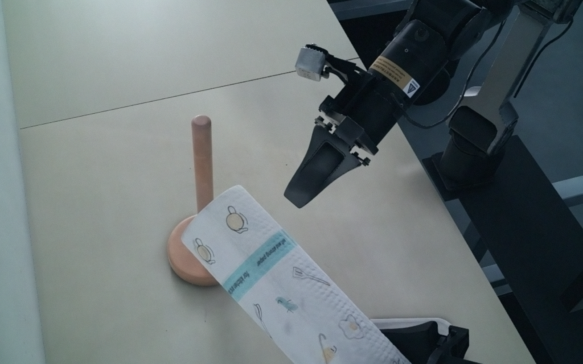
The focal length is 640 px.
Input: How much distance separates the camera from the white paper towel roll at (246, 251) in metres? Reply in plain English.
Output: The depth of the white paper towel roll at (246, 251) is 0.586 m.
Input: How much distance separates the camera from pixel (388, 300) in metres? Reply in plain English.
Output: The depth of pixel (388, 300) is 1.031 m.
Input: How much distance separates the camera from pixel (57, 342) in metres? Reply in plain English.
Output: The depth of pixel (57, 342) is 0.952 m.
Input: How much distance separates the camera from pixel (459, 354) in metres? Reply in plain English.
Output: The depth of pixel (459, 354) is 0.603 m.
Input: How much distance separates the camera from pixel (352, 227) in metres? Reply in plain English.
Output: The depth of pixel (352, 227) is 1.110 m.
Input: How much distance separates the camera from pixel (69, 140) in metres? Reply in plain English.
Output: The depth of pixel (69, 140) is 1.182 m.
